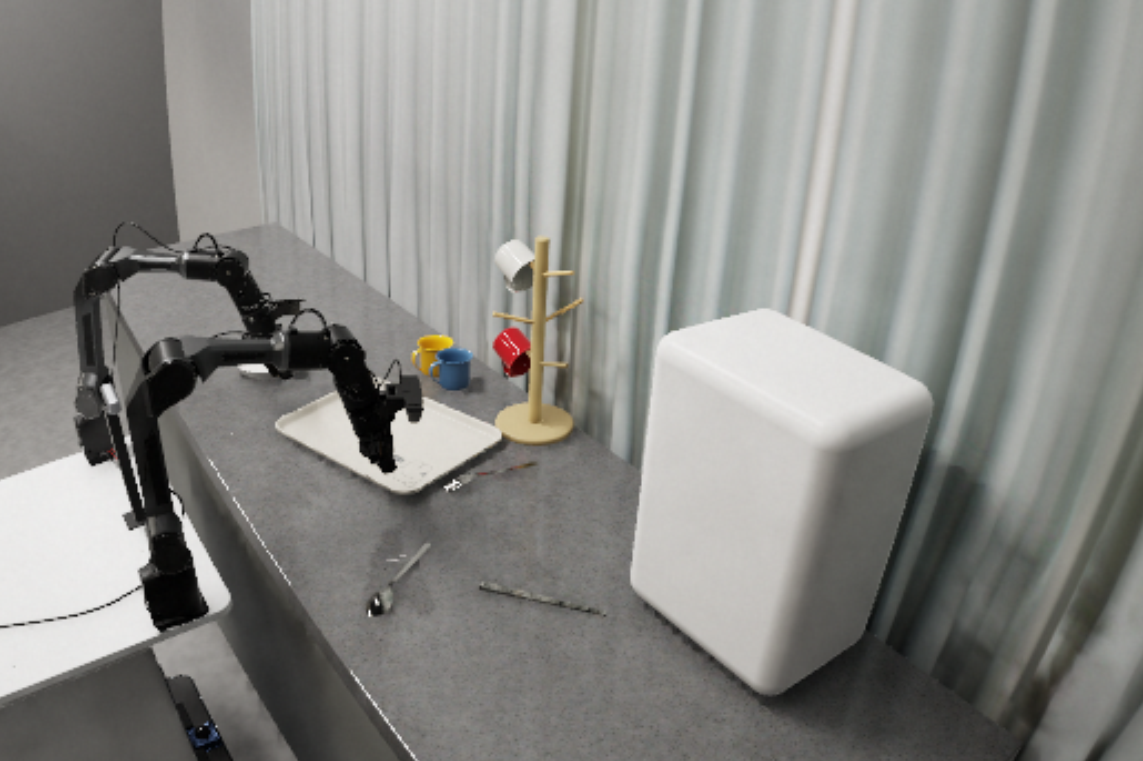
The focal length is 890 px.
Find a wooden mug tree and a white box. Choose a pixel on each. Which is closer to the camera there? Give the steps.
Wooden mug tree: pixel (544, 427), depth ≈ 166.9 cm
White box: pixel (742, 484), depth ≈ 101.7 cm
Depths: 101.7 < 166.9
Closer: white box
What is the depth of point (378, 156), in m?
2.091
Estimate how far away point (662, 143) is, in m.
1.320
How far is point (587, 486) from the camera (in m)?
1.531
